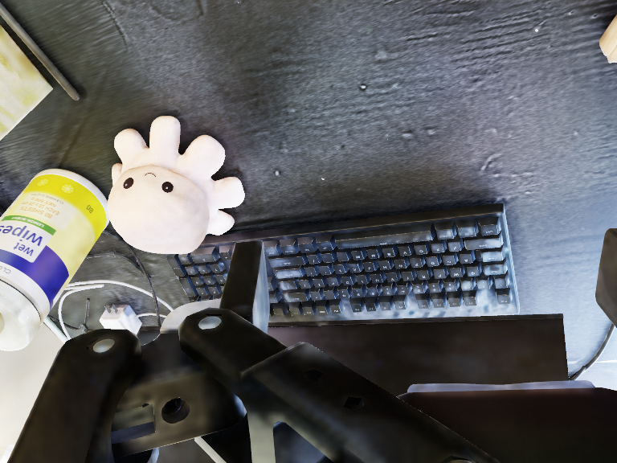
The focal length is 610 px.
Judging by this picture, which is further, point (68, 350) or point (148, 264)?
point (148, 264)

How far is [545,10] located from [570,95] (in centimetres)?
8.9

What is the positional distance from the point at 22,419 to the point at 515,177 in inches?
53.65

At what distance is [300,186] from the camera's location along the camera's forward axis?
71.6 centimetres

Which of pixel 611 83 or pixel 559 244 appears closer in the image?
pixel 611 83

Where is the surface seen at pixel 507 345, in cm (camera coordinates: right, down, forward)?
(20.6, 11.8, 62.8)

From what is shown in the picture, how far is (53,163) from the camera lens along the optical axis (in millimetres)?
775

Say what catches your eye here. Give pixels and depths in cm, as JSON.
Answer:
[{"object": "wipes canister", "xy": [61, 210], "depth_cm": 73.2}, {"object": "thin pen", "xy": [54, 73], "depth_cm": 66.7}]

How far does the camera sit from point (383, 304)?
2.504ft

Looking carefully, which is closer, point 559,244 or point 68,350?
point 68,350

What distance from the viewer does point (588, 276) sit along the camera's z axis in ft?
2.36

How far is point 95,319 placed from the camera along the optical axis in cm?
100.3

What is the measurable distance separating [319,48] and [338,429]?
1.806 feet

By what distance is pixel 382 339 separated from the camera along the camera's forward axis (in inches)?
26.99

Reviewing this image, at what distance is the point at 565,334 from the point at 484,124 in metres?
0.34

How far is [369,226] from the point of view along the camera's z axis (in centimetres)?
70.8

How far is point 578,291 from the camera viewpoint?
2.425 ft

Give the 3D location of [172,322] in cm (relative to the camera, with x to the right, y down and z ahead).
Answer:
(-2.8, 1.9, 12.5)
